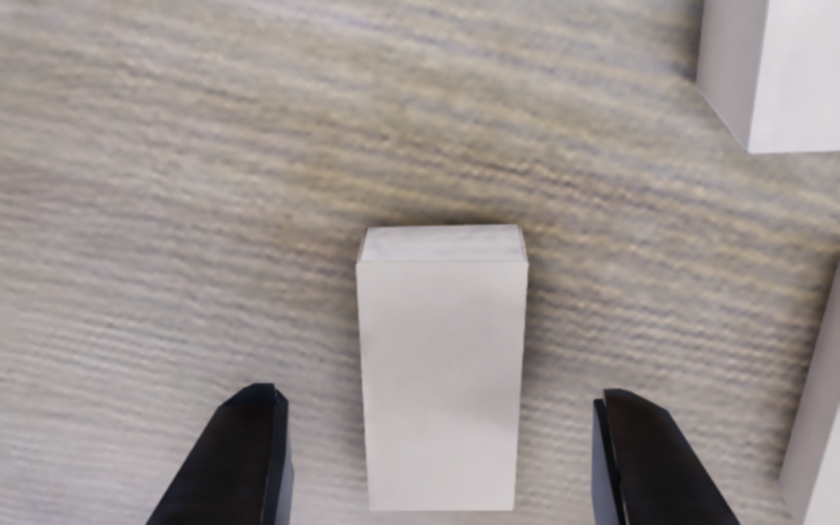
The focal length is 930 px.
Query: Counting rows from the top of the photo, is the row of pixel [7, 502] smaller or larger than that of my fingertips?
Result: larger
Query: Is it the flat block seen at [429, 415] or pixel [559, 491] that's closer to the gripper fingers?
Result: the flat block seen at [429, 415]
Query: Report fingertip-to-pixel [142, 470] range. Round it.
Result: 3 inches
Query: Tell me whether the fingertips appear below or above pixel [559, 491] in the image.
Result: above
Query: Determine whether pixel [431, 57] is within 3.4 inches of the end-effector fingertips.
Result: yes
